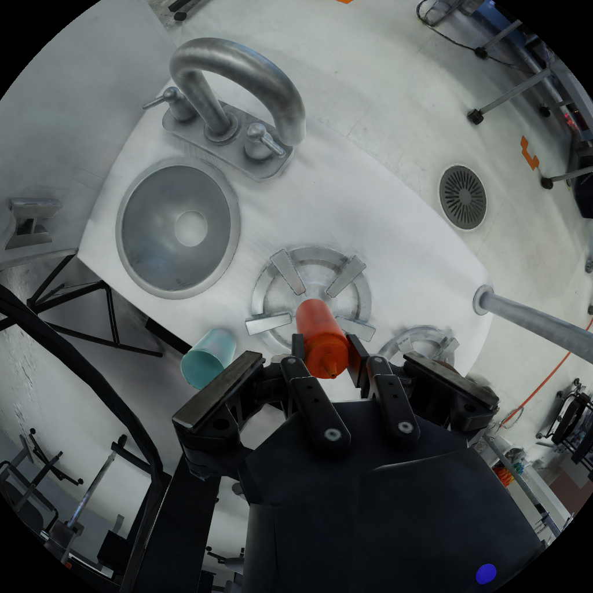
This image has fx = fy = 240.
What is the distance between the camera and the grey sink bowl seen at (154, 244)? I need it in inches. It's roughly 11.3 in from the lens.
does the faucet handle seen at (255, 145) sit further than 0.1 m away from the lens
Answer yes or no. Yes.
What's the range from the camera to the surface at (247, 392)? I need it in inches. The depth is 4.6 in.
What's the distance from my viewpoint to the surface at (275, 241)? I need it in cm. The camera is 25.1 cm from the surface at (275, 241).
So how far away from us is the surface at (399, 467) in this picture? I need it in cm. That's 3.7 cm.
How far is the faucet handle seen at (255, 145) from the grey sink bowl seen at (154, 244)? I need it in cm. Straight line: 19.7 cm.
